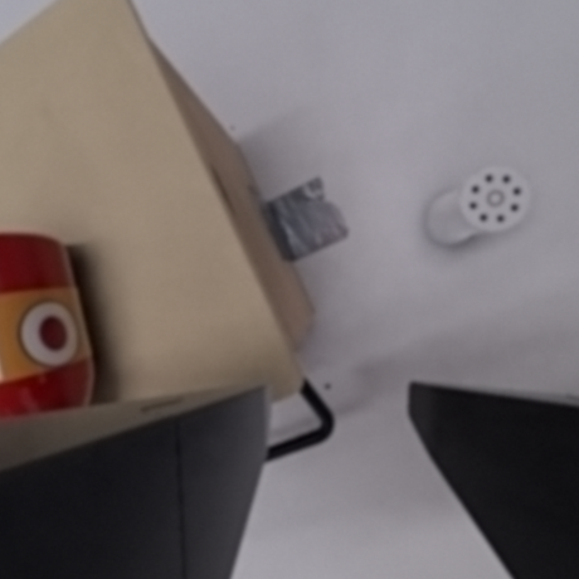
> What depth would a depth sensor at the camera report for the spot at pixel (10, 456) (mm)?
approx. 17 millimetres
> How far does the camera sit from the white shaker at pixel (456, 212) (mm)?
approx. 133 millimetres
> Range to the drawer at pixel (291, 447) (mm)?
approx. 156 millimetres
